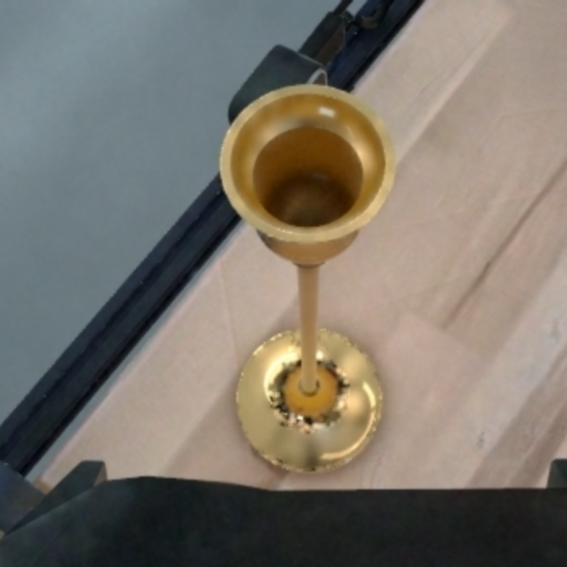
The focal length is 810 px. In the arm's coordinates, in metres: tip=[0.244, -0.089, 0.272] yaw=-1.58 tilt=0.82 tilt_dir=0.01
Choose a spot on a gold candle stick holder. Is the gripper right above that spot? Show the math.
Gold candle stick holder: pixel (311, 418)
Spot straight below the gripper: (317, 527)
Gap right in the picture ≈ -0.002 m
Gap up in the picture ≈ 0.046 m
Picture right, in the arm's axes = (cos(yaw), sin(yaw)) = (cos(-1.58), sin(-1.58)) = (-0.009, -1.000)
Picture up, in the arm's axes = (-sin(yaw), cos(yaw)) = (1.000, -0.009)
Move = gap right · picture right + gap up · picture up = -0.002 · (-0.009, -1.000) + 0.046 · (1.000, -0.009) = (0.046, 0.002) m
Target = tip + move = (0.244, -0.089) + (0.046, 0.002) = (0.290, -0.087) m
Length of the move = √(0.046² + 0.002²) = 0.046 m
Lined up (within 0.02 m)? 0.046 ≥ 0.02, so no
